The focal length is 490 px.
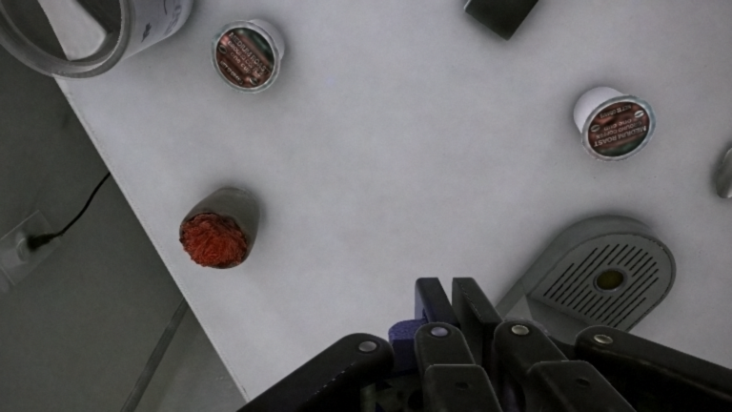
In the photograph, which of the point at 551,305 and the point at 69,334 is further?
the point at 69,334

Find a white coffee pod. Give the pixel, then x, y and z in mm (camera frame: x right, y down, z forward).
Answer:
[250,64], at (-81, -99, 346)

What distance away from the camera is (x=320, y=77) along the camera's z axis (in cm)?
39.4

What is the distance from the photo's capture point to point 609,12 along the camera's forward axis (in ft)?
1.166

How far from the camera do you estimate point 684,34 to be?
35.9cm

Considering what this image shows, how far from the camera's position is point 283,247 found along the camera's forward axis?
1.574 ft

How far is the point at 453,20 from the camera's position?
1.199ft

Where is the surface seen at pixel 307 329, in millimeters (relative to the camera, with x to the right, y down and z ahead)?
(-63, 133, 532)

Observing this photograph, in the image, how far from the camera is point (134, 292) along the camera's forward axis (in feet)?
3.325

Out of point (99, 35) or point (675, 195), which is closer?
point (99, 35)

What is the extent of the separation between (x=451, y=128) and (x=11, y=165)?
0.744 m

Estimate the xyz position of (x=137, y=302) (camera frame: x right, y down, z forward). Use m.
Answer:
(-0.468, 0.199, 1.016)

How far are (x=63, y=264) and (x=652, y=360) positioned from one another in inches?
37.33

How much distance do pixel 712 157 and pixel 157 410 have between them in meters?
1.038

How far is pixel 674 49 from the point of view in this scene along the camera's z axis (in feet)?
1.195

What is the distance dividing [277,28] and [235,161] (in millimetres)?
123

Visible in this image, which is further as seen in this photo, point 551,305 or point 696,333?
point 696,333

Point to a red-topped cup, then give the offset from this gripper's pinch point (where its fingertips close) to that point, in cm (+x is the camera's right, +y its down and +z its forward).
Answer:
(222,235), offset (-14.4, -0.9, 23.6)

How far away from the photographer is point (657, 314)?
0.487 metres
